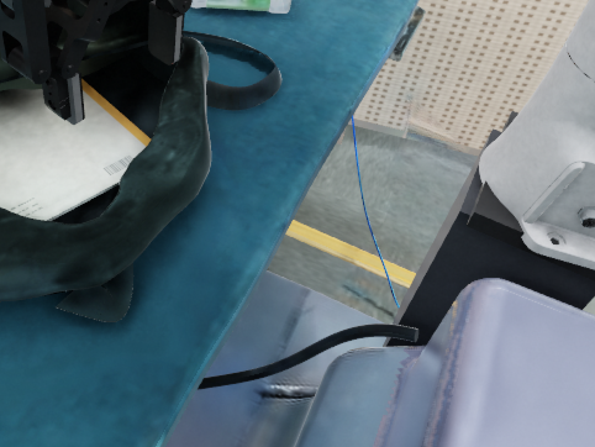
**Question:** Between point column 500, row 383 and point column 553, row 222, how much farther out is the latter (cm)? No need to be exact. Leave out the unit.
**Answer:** 12

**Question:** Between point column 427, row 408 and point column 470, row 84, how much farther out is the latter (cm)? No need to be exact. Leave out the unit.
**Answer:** 110

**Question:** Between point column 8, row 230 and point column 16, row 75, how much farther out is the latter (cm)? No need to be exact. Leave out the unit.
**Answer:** 7

